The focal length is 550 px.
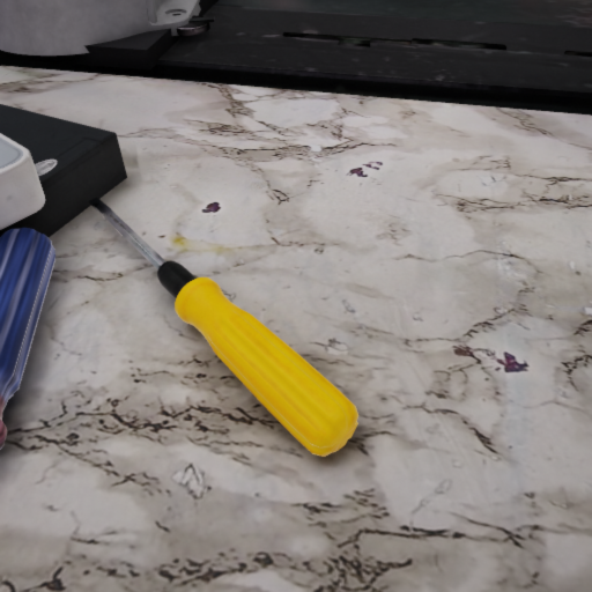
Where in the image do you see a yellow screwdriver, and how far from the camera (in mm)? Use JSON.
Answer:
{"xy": [300, 402], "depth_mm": 164}

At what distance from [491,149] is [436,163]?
0.118ft

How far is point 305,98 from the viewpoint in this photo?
0.355 metres

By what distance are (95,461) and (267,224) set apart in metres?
0.131

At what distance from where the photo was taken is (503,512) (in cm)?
15.7

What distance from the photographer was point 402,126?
32.6 cm

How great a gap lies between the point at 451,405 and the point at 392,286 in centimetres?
6.0

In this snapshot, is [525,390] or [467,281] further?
[467,281]

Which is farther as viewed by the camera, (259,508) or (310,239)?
(310,239)

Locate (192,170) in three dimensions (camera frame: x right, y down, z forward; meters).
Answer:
(-0.055, -0.067, 0.293)

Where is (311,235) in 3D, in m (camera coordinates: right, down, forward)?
(0.007, -0.028, 0.251)

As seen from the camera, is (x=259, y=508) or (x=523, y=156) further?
(x=523, y=156)

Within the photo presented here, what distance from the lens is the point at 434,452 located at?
0.171 m

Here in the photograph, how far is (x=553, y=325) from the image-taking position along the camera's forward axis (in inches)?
8.21

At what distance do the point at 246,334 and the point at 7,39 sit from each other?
1.139ft

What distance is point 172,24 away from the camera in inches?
16.41

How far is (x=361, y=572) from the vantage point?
14.5 cm

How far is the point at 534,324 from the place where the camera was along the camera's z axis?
0.686ft
